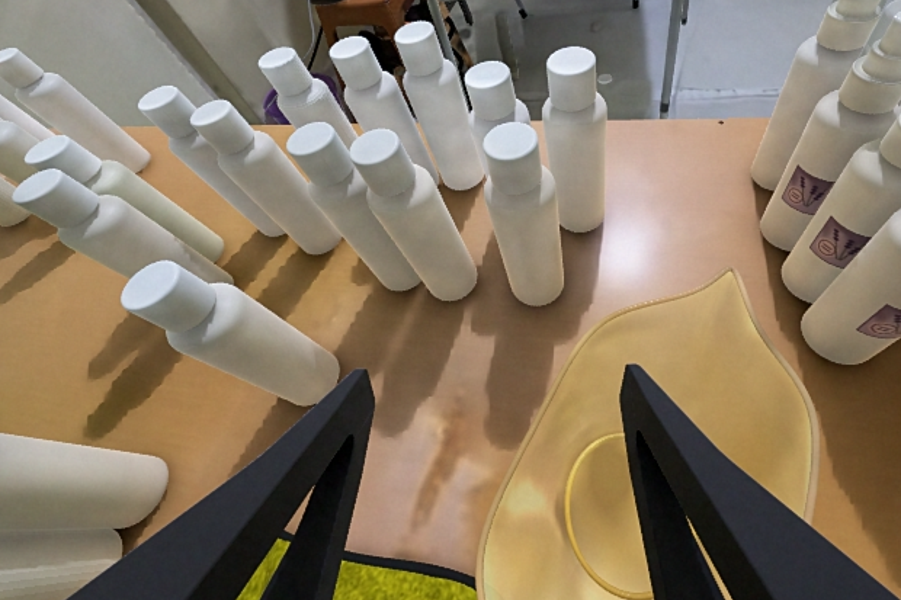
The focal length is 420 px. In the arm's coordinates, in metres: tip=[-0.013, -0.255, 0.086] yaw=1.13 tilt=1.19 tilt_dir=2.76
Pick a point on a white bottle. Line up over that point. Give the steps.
White bottle: at (105, 240)
Spot straight below the gripper: (550, 465)
Error right in the picture ≈ -0.252 m
Error up in the picture ≈ 0.113 m
Picture right, in the arm's axes = (cos(yaw), sin(yaw)) = (cos(1.13), sin(1.13)) = (0.427, 0.904)
Picture up, in the arm's axes = (-sin(yaw), cos(yaw)) = (-0.904, 0.427)
Move = error right × picture right + error up × picture up = -0.252 × (0.427, 0.904) + 0.113 × (-0.904, 0.427) = (-0.210, -0.180) m
Target = tip + move = (-0.013, -0.255) + (-0.210, -0.180) = (-0.223, -0.435) m
Distance to move = √((-0.210)² + (-0.180)²) = 0.277 m
Lined up already (within 0.02 m)? 0.277 ≥ 0.02, so no
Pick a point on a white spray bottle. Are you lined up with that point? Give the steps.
White spray bottle: at (898, 294)
Spot straight below the gripper: (550, 465)
Error right in the picture ≈ 0.155 m
Error up in the picture ≈ 0.050 m
Picture right, in the arm's axes = (cos(yaw), sin(yaw)) = (cos(1.13), sin(1.13)) = (0.427, 0.904)
Picture up, in the arm's axes = (-sin(yaw), cos(yaw)) = (-0.904, 0.427)
Move = error right × picture right + error up × picture up = 0.155 × (0.427, 0.904) + 0.050 × (-0.904, 0.427) = (0.021, 0.161) m
Target = tip + move = (-0.013, -0.255) + (0.021, 0.161) = (0.008, -0.094) m
Distance to move = √(0.021² + 0.161²) = 0.162 m
Lined up (within 0.02 m)? 0.162 ≥ 0.02, so no
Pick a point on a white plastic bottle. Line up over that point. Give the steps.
White plastic bottle: at (256, 352)
Spot straight below the gripper: (550, 465)
Error right in the picture ≈ -0.141 m
Error up in the picture ≈ 0.045 m
Picture right, in the arm's axes = (cos(yaw), sin(yaw)) = (cos(1.13), sin(1.13)) = (0.427, 0.904)
Picture up, in the arm's axes = (-sin(yaw), cos(yaw)) = (-0.904, 0.427)
Move = error right × picture right + error up × picture up = -0.141 × (0.427, 0.904) + 0.045 × (-0.904, 0.427) = (-0.101, -0.108) m
Target = tip + move = (-0.013, -0.255) + (-0.101, -0.108) = (-0.114, -0.363) m
Distance to move = √((-0.101)² + (-0.108)²) = 0.148 m
Lined up already (within 0.02 m)? 0.148 ≥ 0.02, so no
